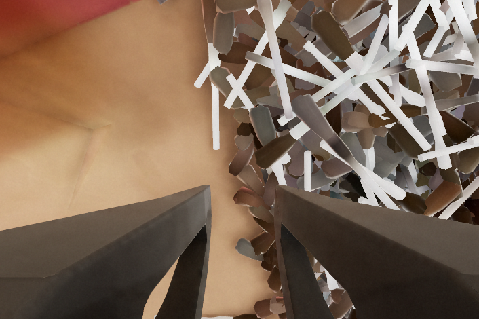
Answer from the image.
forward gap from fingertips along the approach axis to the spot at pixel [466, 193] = 1.3 cm.
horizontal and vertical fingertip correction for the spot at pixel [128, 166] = Left: 4.9 cm and up: 0.0 cm.
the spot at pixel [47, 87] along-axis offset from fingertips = 3.2 cm.
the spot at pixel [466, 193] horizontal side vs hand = Right.
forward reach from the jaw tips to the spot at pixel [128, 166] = 3.1 cm.
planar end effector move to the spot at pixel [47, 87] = Left: 7.7 cm and up: 3.4 cm.
